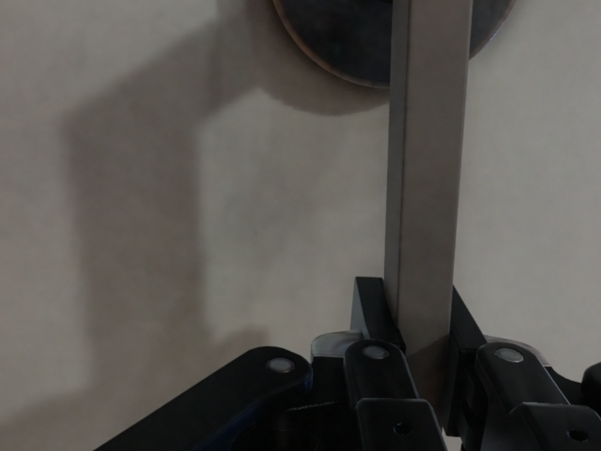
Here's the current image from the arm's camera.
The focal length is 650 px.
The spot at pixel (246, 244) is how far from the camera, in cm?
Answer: about 20.3 cm
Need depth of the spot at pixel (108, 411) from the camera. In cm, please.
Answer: about 22.2 cm
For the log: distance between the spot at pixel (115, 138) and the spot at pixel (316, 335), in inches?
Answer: about 3.5 in
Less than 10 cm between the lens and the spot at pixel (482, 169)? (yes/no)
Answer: no
